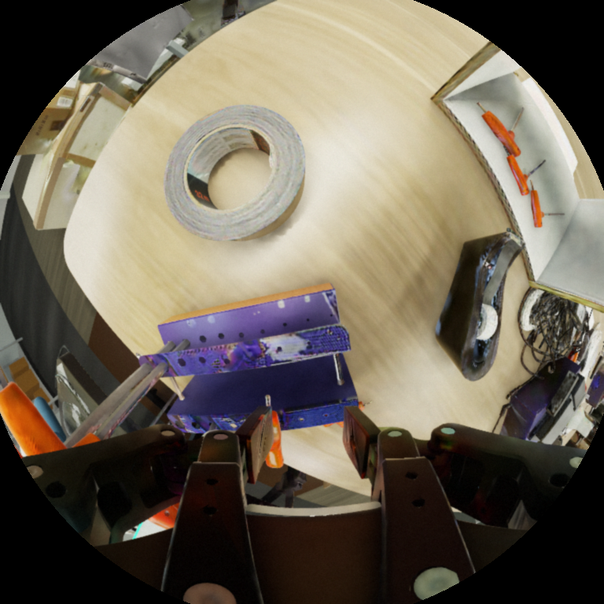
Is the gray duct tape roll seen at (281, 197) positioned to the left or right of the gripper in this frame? left
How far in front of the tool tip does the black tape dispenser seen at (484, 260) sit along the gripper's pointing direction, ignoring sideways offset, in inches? 2.0 in
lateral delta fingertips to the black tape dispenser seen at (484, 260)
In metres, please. right 0.181 m
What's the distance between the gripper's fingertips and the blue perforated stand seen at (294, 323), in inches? 4.2 in
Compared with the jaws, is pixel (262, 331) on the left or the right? left
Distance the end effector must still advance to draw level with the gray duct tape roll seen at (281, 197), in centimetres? 3.4 cm
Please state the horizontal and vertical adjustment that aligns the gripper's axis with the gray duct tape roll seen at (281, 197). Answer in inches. left 0.7 in, up 5.9 in
